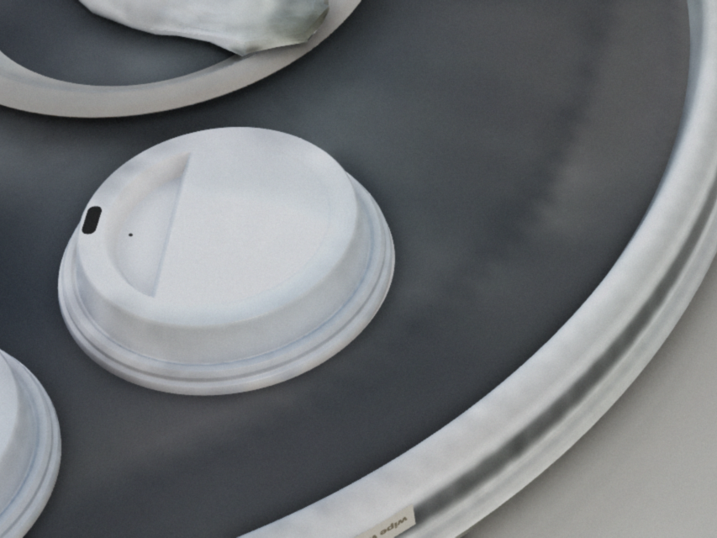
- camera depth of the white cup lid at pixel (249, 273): 0.674 metres
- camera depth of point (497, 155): 0.722 metres
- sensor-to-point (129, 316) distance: 0.670 metres
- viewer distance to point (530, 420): 0.646 metres
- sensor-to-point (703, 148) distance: 0.700 metres
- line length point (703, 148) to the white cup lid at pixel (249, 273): 0.131 metres
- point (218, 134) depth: 0.712 metres
